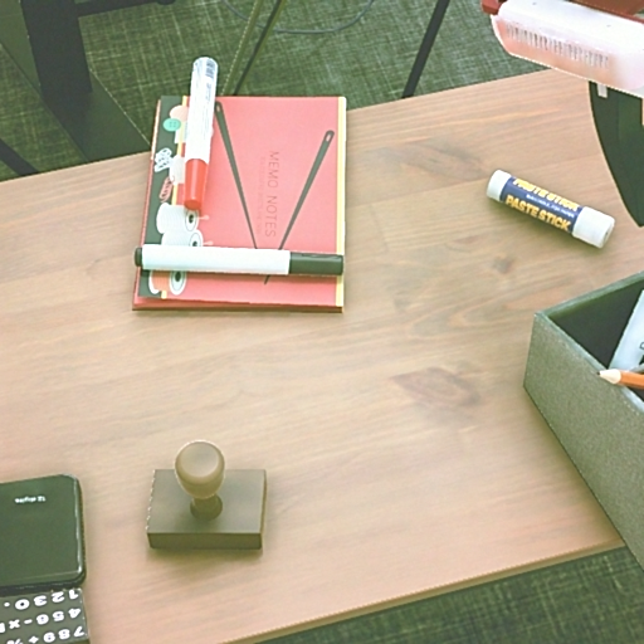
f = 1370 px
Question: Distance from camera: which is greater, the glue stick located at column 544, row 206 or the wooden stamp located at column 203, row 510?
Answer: The glue stick.

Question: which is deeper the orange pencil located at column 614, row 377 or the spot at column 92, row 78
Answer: The spot at column 92, row 78.

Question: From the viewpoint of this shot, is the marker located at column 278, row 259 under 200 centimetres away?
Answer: Yep.

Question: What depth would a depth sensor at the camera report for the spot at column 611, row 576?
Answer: 157.1 centimetres.

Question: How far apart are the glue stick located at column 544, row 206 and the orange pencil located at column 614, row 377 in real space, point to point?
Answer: 22.2 centimetres.

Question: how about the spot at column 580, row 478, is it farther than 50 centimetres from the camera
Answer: Yep.

